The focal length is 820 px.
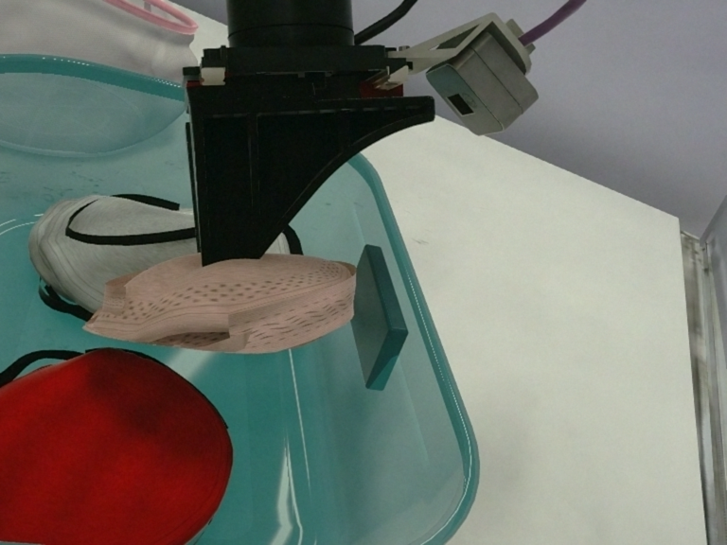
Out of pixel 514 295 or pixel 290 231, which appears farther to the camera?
pixel 514 295

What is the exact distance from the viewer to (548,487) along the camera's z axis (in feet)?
1.45

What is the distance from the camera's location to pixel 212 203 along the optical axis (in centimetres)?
34.2

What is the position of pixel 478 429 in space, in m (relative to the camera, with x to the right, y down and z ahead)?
(0.065, 0.089, 0.465)

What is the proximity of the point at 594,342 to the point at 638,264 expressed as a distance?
0.575 ft

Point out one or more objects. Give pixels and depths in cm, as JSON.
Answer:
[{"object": "beige pink bra", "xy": [285, 287], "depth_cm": 33.1}]

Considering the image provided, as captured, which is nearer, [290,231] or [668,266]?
[290,231]

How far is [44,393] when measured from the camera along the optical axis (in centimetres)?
31.9

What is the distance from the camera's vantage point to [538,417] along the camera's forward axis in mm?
492

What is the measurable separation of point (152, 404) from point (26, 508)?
75mm

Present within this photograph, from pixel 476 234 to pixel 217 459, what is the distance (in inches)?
15.29

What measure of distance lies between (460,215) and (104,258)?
35.4 centimetres

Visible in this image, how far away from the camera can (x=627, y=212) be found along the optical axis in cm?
84.1

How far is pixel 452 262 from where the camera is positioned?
62.5 centimetres

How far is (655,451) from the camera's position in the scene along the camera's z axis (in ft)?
1.65

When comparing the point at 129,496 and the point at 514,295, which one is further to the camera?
the point at 514,295

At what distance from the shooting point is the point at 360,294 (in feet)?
1.41

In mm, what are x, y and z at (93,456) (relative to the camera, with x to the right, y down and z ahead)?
(-101, 69, 305)
